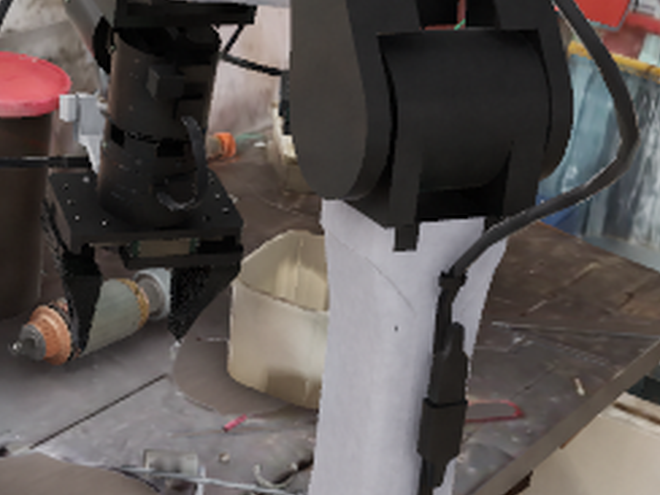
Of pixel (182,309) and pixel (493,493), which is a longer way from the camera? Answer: Pixel (493,493)
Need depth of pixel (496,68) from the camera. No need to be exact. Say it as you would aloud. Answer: Sixty centimetres
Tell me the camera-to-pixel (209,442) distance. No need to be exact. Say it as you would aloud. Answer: One hundred eight centimetres
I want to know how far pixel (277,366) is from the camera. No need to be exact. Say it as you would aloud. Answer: One hundred thirteen centimetres
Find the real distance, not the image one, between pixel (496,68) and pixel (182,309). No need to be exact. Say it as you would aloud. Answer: Thirty-nine centimetres
